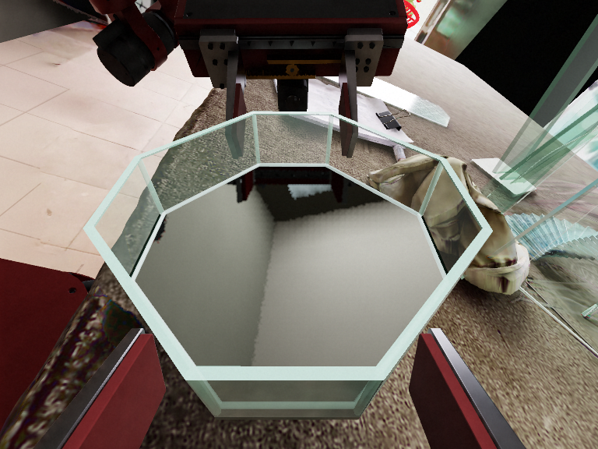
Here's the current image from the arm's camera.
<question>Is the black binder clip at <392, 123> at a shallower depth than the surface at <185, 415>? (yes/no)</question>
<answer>No.</answer>
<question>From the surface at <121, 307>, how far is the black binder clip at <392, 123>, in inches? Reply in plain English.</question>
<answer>Close to 18.0 inches.</answer>
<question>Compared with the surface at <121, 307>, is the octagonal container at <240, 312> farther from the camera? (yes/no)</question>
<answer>No.</answer>
